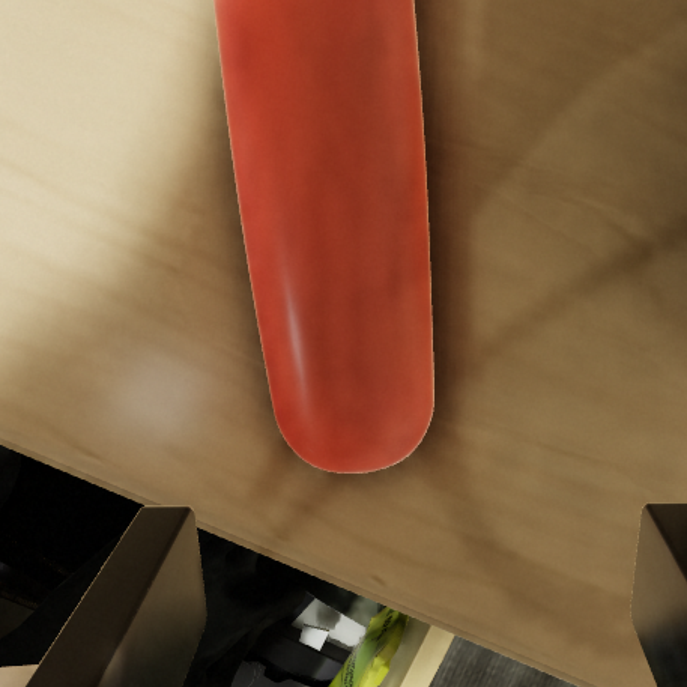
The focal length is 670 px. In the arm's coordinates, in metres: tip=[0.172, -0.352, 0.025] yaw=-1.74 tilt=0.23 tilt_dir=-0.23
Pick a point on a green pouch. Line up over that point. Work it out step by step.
Green pouch: at (363, 683)
Spot straight below the gripper: (413, 449)
Gap right in the picture ≈ -0.021 m
Gap up in the picture ≈ -0.152 m
Picture right, in the arm's axes = (cos(yaw), sin(yaw)) = (cos(-1.74), sin(-1.74)) = (-0.168, -0.986)
Picture up, in the arm's axes = (-sin(yaw), cos(yaw)) = (0.986, -0.168)
Move = gap right × picture right + gap up × picture up = -0.021 × (-0.168, -0.986) + (-0.152) × (0.986, -0.168) = (-0.146, 0.046) m
Target = tip + move = (0.172, -0.352) + (-0.146, 0.046) = (0.026, -0.306) m
Distance to move = √((-0.146)² + 0.046²) = 0.153 m
Lined up before the move (within 0.02 m)? 0.153 ≥ 0.02, so no
